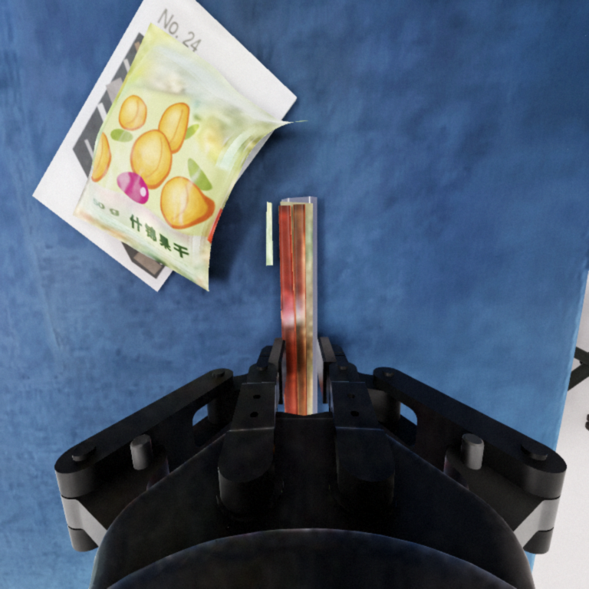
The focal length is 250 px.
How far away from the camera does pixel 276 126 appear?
0.394 ft

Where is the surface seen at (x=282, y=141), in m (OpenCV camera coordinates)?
(-0.007, -0.087, 0.145)

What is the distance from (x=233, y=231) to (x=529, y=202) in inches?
6.87

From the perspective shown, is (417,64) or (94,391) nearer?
(417,64)

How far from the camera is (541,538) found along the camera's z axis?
63 millimetres

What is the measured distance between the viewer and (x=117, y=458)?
6.9cm

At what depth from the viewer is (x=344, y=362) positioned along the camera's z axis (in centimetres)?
11.5

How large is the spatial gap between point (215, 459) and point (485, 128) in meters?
0.199

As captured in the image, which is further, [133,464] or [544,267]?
[544,267]

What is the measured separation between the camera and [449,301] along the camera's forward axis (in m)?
0.160

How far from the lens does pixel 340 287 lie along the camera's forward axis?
16.0 cm

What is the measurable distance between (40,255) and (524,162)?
29.4 cm

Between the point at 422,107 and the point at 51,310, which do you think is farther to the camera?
the point at 51,310

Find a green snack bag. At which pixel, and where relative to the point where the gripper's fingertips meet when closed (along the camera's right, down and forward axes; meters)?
[172, 189], offset (-0.062, -0.087, -0.032)

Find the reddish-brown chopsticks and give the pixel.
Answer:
[304,285]

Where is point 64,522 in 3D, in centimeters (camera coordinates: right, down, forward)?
(-18.0, 17.9, 20.0)

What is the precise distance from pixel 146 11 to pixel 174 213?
0.109 m

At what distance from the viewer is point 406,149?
0.144 metres

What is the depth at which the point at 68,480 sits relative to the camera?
62 mm
